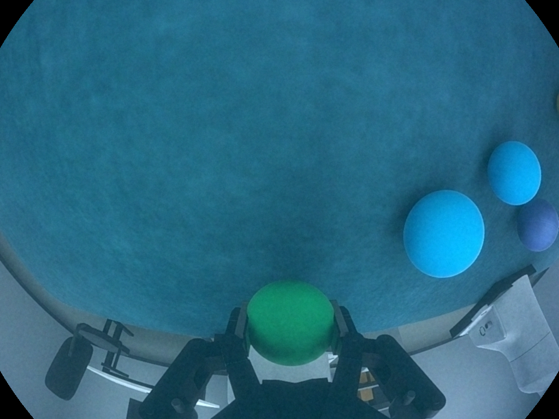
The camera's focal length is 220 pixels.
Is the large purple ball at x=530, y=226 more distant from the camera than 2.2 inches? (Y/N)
Y
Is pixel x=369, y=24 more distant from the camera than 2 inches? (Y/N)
Y
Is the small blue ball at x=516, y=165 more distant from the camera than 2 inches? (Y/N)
Y
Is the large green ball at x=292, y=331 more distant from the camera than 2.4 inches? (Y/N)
Y
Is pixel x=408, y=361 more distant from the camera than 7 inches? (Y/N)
N
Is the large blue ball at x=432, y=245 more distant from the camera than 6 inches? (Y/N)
N
